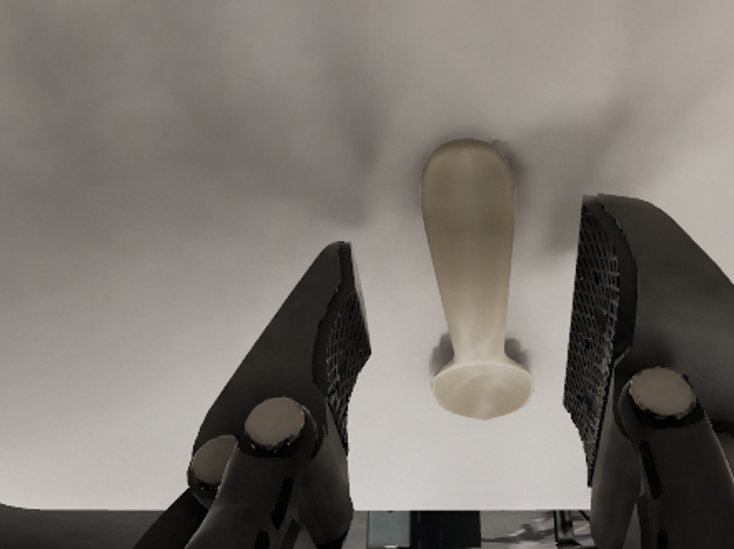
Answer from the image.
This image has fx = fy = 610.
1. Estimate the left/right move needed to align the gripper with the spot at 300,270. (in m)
0.043 m to the left, roughly.
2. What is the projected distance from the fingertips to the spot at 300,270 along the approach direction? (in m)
Roughly 0.016 m.
